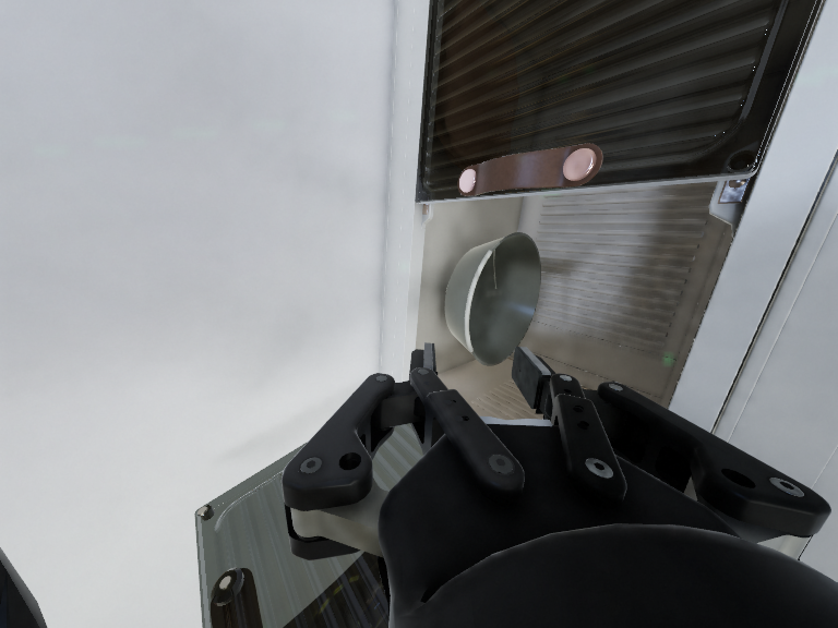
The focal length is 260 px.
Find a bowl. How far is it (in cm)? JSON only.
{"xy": [489, 288], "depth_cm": 41.2}
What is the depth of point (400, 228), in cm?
26.2
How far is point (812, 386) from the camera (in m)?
0.10
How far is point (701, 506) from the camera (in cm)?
6.3
